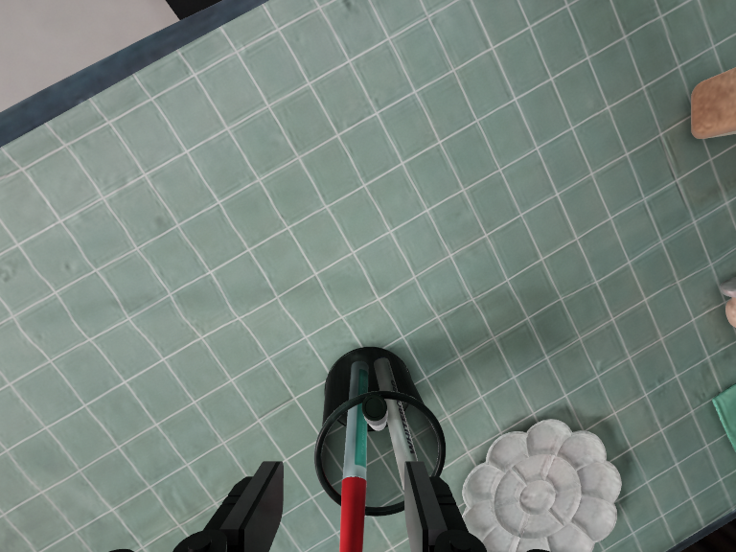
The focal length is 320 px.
Operator: How much distance separates the camera from the point at (7, 138), in centimeters? Roughly is fine. Leave out the unit.
Robot: 26
Operator: How far is the point at (229, 19) away from the point at (260, 544), in centimeters? Roughly is fine. Leave out the unit.
Robot: 34
Operator: If you stretched a string from the point at (7, 138) straight to the point at (463, 514), how long would it be, in centimeters? Roughly is fine. Leave out the unit.
Robot: 52
Operator: Relative to the camera, is the point at (197, 29) nearer than the point at (593, 462)?
Robot: Yes.
Operator: is the point at (260, 544) closer than 4 centimetres to the camera
Robot: No.
Operator: the point at (463, 514) further from lens than the point at (229, 19)
Robot: Yes.
